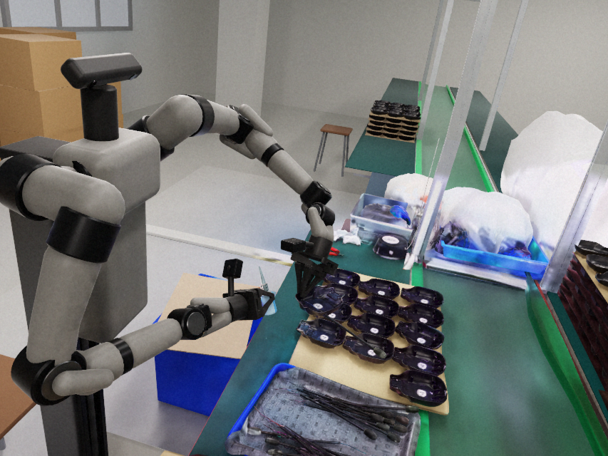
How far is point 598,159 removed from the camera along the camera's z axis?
1424 millimetres

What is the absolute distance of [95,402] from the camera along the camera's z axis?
3.860 ft

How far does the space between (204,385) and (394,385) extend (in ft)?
3.186

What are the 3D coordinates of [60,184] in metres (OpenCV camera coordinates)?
(-0.352, -0.062, 0.665)

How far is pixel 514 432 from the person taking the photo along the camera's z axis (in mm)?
1054

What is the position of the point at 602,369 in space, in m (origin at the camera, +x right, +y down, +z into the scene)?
(0.777, 0.368, 1.240)

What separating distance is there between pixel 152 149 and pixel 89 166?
0.499ft

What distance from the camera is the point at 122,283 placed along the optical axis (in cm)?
93.2

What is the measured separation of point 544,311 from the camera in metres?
1.479

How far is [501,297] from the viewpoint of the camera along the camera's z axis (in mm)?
1587

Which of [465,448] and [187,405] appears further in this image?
[187,405]

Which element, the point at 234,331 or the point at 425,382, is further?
the point at 234,331

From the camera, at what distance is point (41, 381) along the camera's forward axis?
0.663 m

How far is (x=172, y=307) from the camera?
6.083 feet

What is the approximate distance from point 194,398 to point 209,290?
0.440 m

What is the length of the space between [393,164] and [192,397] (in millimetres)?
1729

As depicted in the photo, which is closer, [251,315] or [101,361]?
[101,361]

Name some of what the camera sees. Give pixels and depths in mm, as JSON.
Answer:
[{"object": "black plastic shell", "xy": [420, 385], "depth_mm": 1090}, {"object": "metal post", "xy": [485, 24], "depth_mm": 1346}]
